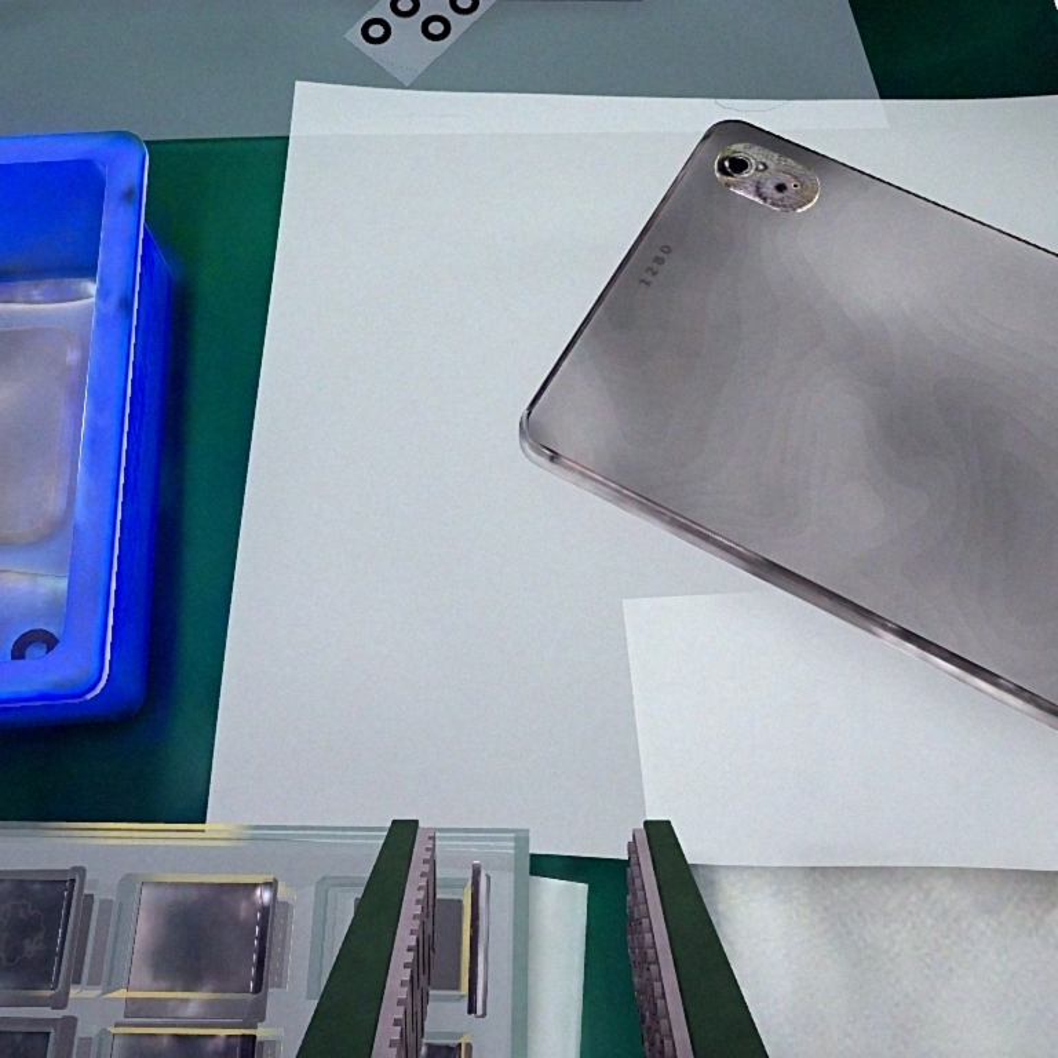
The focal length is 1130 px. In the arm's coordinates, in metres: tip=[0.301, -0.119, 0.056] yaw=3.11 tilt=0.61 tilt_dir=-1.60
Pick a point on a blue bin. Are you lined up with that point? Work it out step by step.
Blue bin: at (53, 216)
Spot straight below the gripper: (530, 916)
Error right in the picture: about -0.131 m
Error up in the picture: about 0.180 m
Picture right, in the arm's axes = (cos(yaw), sin(yaw)) = (cos(3.11), sin(3.11)) = (-1.000, 0.032)
Picture up, in the arm's axes = (-sin(yaw), cos(yaw)) = (-0.032, -1.000)
Move = error right * picture right + error up * picture up = -0.131 * (-1.000, 0.032) + 0.180 * (-0.032, -1.000) = (0.125, -0.184) m
Goal = tip + move = (0.301, -0.119) + (0.125, -0.184) = (0.426, -0.303) m
Distance to move = sqrt(0.125^2 + (-0.184)^2) = 0.222 m
Lined up (within 0.02 m)? 0.222 >= 0.02, so no
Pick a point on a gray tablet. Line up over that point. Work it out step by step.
Gray tablet: at (828, 413)
Spot straight below the gripper: (530, 916)
Error right in the picture: about 0.079 m
Error up in the picture: about 0.126 m
Picture right, in the arm's axes = (cos(yaw), sin(yaw)) = (cos(3.11), sin(3.11)) = (-1.000, 0.032)
Picture up, in the arm's axes = (-sin(yaw), cos(yaw)) = (-0.032, -1.000)
Move = error right * picture right + error up * picture up = 0.079 * (-1.000, 0.032) + 0.126 * (-0.032, -1.000) = (-0.083, -0.123) m
Goal = tip + move = (0.301, -0.119) + (-0.083, -0.123) = (0.218, -0.242) m
Distance to move = sqrt((-0.083)^2 + (-0.123)^2) = 0.148 m
Lined up before moving (within 0.02 m)? 0.148 >= 0.02, so no
